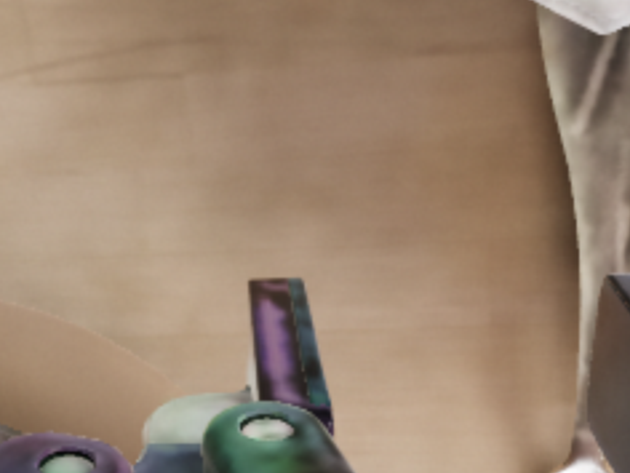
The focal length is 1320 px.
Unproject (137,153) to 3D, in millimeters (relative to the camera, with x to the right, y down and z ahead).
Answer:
(-43, -20, 315)

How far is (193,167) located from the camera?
31.5 centimetres

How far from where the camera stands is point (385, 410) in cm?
34.1

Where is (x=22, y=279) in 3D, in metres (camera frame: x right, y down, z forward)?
(-0.075, 0.011, 0.333)

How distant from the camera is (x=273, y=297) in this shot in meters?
0.156

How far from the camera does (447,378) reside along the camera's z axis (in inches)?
13.20

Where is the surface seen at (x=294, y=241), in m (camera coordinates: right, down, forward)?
(-0.005, 0.001, 0.322)

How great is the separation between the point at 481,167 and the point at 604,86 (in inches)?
1.34

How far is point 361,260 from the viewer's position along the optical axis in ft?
1.058

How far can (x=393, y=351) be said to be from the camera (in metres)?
0.333

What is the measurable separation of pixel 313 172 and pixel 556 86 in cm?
5.9

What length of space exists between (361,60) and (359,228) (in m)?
0.042

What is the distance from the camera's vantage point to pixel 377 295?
1.071ft

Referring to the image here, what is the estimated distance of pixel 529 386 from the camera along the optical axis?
1.097ft

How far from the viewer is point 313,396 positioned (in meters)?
0.132

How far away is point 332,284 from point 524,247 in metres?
0.047
